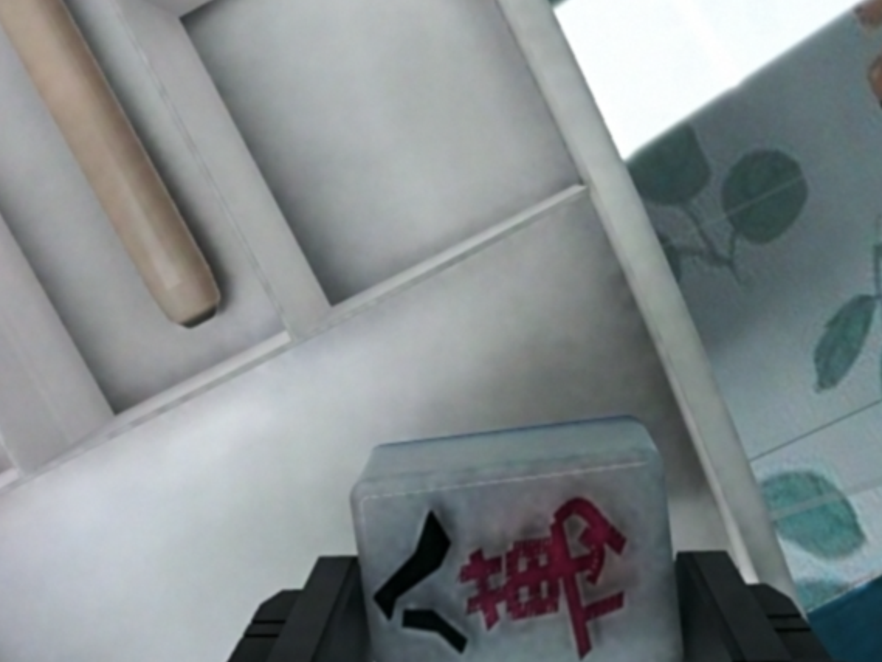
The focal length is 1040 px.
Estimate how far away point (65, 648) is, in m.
0.206
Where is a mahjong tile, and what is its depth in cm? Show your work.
Position in the image: (513, 563)
Endpoints: (361, 575), (671, 541)
Size in the image = √((671 − 361)² + (575 − 541)²) = 312 px
True size ≈ 4.3 cm
Distance = focal length × true size / size in the image = 1040 × 4.3 / 312 = 14.3 cm
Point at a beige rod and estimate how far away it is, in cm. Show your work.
Position in the image: (109, 141)
Endpoints: (48, 112), (105, 80)
Size in the image = √((105 − 48)² + (112 − 80)²) = 65 px
True size ≈ 1.1 cm
Distance = focal length × true size / size in the image = 1040 × 1.1 / 65 = 17.6 cm
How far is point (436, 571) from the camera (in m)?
0.144
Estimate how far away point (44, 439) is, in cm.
16.8
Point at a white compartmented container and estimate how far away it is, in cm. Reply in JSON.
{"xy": [68, 413], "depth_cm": 18.0}
